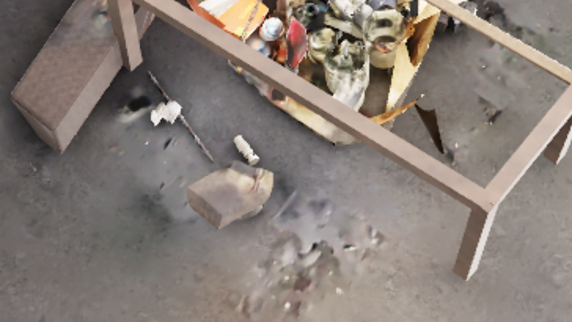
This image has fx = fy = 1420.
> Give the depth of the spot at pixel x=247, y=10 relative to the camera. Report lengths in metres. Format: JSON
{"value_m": 1.96}
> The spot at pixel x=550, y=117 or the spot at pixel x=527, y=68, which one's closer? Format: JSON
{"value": "spot at pixel x=550, y=117"}
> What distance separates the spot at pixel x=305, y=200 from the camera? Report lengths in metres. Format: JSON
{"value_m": 1.89}
